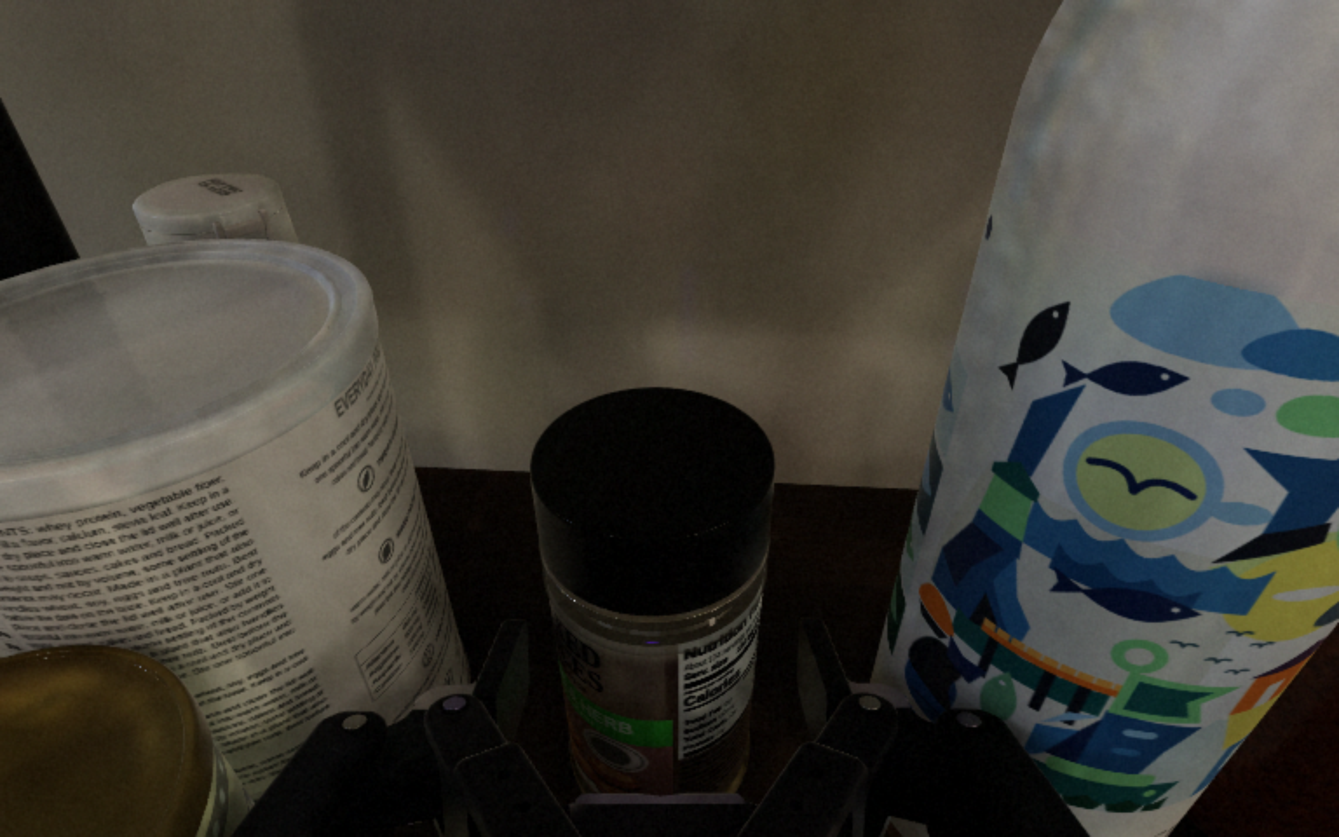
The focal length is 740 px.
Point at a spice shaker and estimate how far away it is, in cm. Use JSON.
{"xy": [642, 687], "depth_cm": 17.0}
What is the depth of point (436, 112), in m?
0.358
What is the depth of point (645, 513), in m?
0.148
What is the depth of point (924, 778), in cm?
14.7
